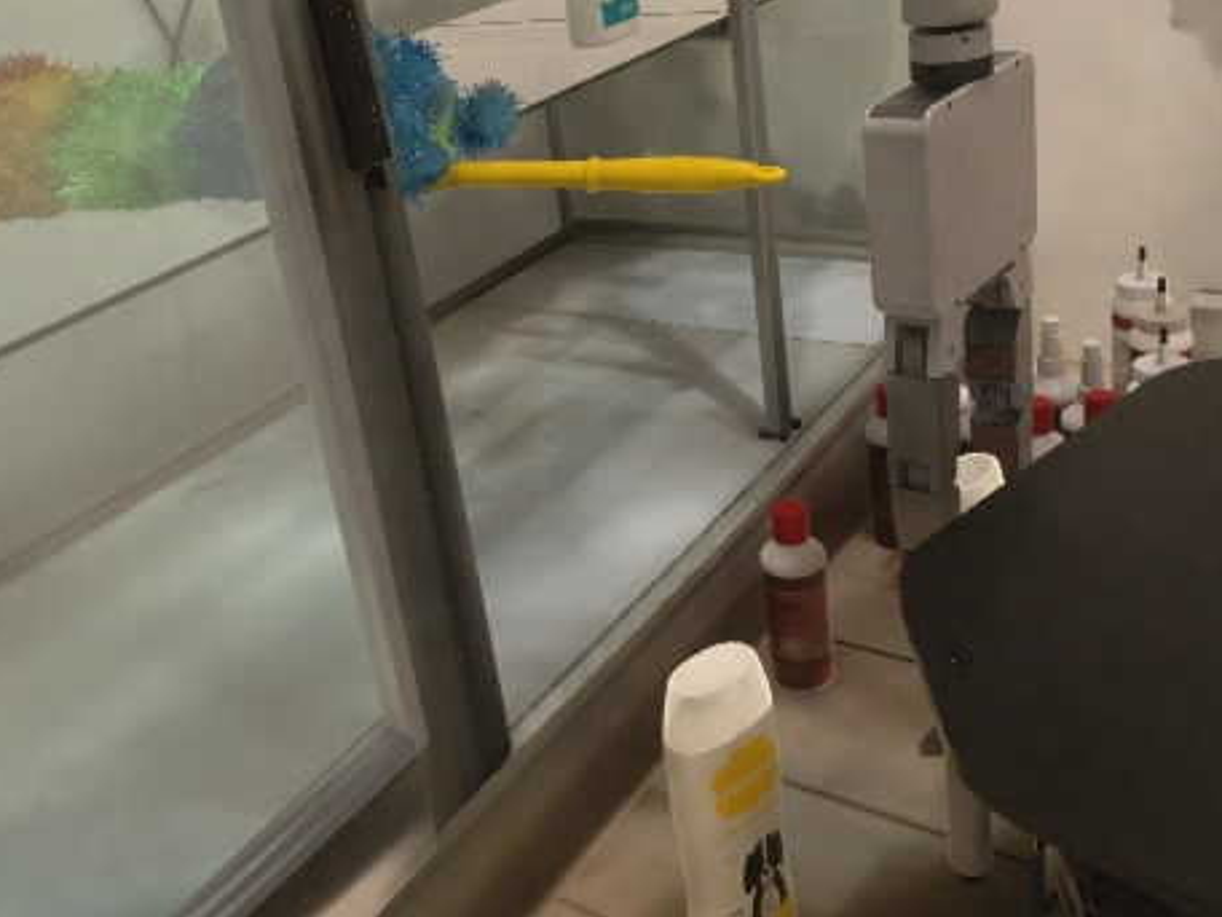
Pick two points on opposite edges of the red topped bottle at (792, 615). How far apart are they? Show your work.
True size ≈ 4.7 cm
Opposite edges: (766, 618), (830, 612)
Apparent size = √((830 − 766)² + (618 − 612)²) = 64 px
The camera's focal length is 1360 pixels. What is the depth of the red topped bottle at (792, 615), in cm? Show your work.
Depth = focal length × true size ÷ apparent size = 1360 × 4.7 ÷ 64 = 99.9 cm
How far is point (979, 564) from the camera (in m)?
0.684
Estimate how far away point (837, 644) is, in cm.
106.9
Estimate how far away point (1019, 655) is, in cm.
61.3
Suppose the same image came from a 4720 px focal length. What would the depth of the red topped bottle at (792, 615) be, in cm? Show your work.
Depth = focal length × true size ÷ apparent size = 4720 × 4.7 ÷ 64 = 346.6 cm
